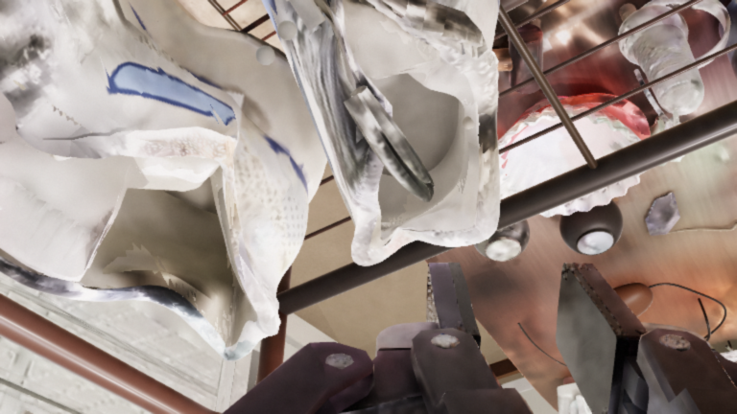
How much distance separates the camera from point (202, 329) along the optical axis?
10.32 inches

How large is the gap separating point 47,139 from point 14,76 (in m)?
0.020

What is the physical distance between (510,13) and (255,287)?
0.471 meters

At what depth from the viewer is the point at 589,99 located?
665mm

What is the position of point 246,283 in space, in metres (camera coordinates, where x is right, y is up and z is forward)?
(-0.041, -0.025, 0.239)

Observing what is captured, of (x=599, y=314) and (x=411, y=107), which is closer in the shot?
(x=599, y=314)

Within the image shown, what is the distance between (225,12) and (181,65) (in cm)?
24.5

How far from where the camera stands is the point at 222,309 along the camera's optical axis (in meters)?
0.265

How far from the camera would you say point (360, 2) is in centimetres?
16.6

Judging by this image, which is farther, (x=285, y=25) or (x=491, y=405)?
(x=285, y=25)

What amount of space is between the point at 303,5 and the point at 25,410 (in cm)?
157.9

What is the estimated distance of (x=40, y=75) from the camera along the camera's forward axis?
7.87 inches

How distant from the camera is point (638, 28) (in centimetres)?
28.9

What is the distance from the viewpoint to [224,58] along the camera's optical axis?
0.262m

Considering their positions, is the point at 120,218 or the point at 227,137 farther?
the point at 120,218

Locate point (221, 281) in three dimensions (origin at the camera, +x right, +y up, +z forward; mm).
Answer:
(-55, -28, 268)

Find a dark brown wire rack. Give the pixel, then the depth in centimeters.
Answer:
[600, 175], 34.1 centimeters

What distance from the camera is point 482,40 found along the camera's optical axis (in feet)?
0.570
